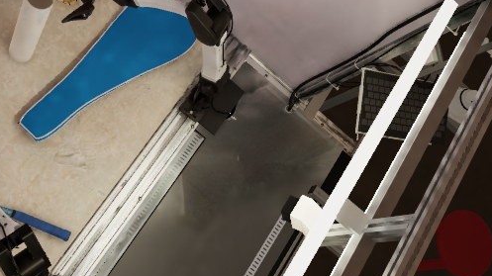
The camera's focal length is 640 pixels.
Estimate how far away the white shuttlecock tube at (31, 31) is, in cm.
155.1
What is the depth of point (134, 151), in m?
1.85
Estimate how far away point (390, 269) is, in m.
0.97
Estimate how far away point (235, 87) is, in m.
2.00
